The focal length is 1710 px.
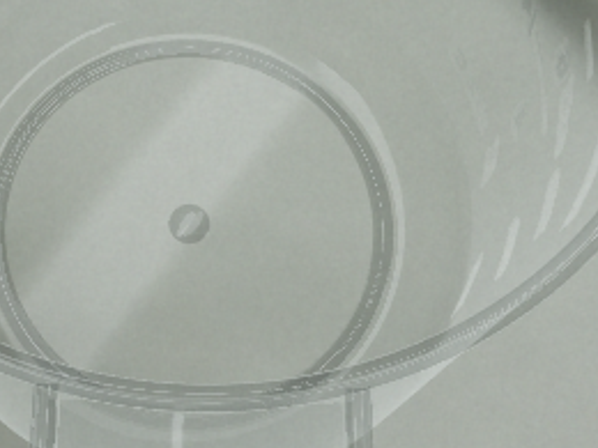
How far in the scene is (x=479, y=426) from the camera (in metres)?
0.300

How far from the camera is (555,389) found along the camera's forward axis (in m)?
0.303

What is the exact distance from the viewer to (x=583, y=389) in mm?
304

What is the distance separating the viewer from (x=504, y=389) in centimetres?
30.2
